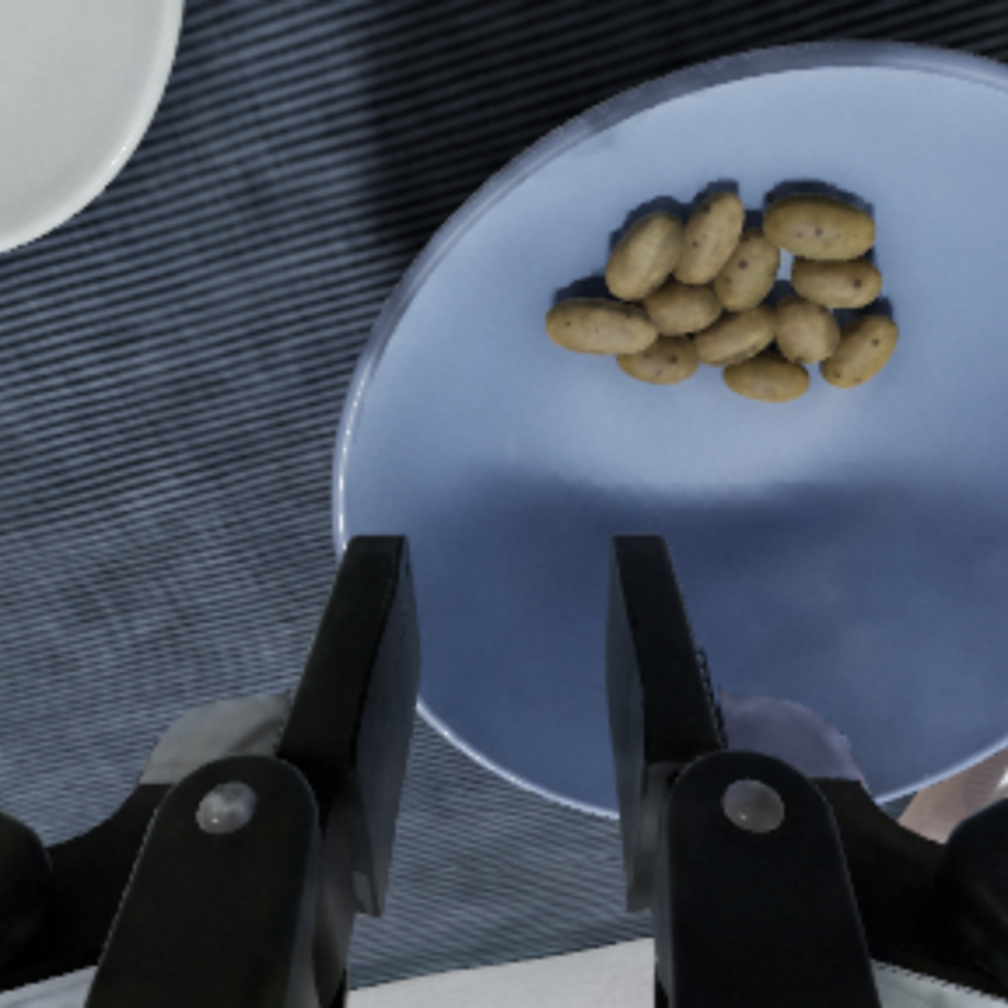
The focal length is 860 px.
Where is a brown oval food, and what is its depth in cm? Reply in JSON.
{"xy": [645, 267], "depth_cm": 17.8}
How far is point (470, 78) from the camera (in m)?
0.18
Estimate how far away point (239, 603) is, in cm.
24.4
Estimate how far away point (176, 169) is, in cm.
18.4
